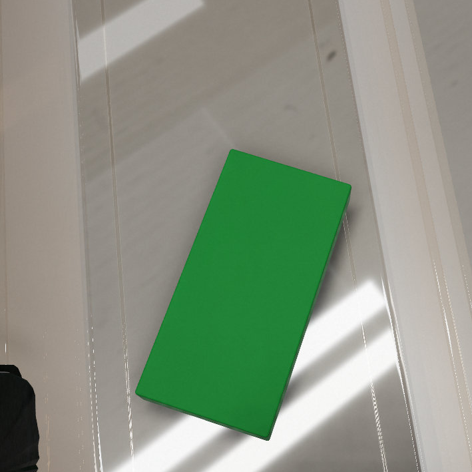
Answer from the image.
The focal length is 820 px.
- Tell me the width of the green toy brick in the real world. Use cm. Number only.
= 3.2
- What is the depth value of the green toy brick, in cm? Number only.
= 19.1
- Along its longest axis, how long is the green toy brick, in cm? Number only.
= 6.4
